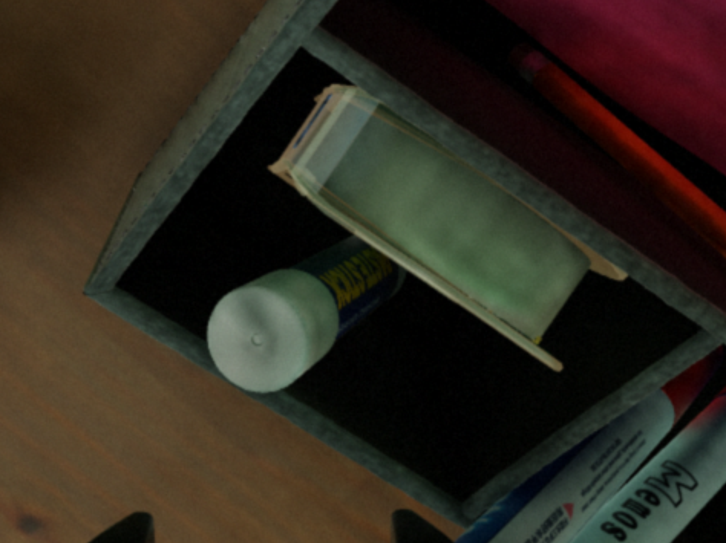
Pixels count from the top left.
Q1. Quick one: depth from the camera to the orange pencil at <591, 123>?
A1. 25.8 cm

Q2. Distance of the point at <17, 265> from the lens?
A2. 29.4 cm

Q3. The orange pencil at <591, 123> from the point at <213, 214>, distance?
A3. 9.4 cm

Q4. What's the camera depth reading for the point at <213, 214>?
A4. 28.4 cm

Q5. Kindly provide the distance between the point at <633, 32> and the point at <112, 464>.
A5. 18.0 cm

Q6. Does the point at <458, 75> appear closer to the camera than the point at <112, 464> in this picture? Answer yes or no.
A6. yes

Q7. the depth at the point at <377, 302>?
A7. 26.2 cm

